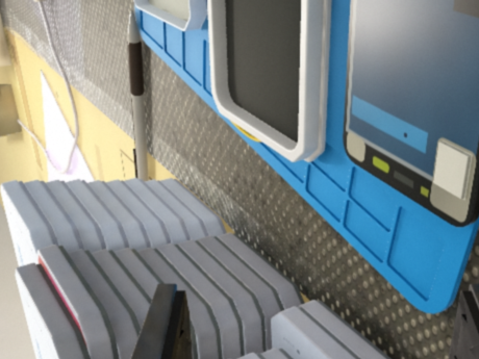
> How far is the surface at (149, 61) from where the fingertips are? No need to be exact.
Around 36 centimetres
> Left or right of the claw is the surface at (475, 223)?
Right
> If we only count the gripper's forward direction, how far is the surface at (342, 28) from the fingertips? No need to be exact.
Around 15 centimetres
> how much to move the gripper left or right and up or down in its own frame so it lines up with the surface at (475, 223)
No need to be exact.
6 centimetres right and 2 centimetres down
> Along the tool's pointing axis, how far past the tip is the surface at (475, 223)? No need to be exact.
Around 8 centimetres
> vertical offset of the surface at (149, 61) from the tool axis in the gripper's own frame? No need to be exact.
5 centimetres down
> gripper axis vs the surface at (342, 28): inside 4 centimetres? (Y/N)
Y
